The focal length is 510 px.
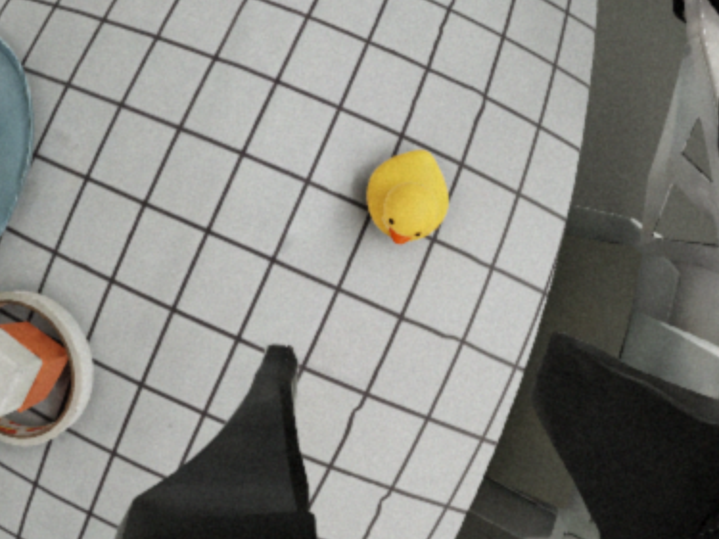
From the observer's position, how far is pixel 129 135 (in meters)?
0.256

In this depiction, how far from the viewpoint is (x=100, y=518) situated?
0.825ft

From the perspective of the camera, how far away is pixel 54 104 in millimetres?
247

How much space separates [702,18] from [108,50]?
389 millimetres

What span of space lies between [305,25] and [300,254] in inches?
5.32

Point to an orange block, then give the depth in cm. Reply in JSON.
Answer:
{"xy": [50, 369], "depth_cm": 22.6}

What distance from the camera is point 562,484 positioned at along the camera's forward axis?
500mm

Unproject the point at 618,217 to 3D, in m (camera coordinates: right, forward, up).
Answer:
(0.319, 0.565, 0.059)

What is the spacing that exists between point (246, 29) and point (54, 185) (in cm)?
14.5

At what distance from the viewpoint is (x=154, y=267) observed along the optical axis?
0.259 m

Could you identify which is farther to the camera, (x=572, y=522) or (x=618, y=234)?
(x=618, y=234)

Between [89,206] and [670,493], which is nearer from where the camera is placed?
[670,493]

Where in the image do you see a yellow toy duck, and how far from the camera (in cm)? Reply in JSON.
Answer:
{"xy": [409, 187], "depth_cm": 24.4}

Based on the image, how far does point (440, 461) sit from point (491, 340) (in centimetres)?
7.7

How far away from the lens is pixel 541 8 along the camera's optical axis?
0.301 m

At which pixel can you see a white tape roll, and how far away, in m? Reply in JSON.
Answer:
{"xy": [18, 434], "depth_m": 0.228}

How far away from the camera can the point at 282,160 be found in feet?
0.889

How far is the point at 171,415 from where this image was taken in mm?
260

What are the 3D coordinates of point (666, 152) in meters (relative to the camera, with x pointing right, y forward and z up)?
(0.266, 0.373, 0.094)

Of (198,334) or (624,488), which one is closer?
(624,488)
